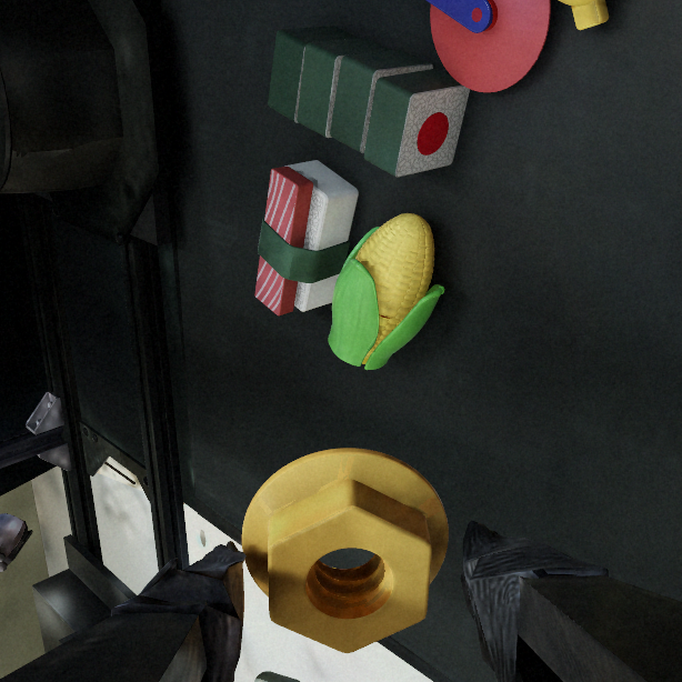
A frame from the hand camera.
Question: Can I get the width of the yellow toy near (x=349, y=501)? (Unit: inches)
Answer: approx. 1.3 in

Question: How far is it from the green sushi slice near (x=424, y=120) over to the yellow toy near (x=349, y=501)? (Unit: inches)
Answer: approx. 10.7 in

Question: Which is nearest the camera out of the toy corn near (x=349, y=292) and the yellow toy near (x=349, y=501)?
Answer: the yellow toy

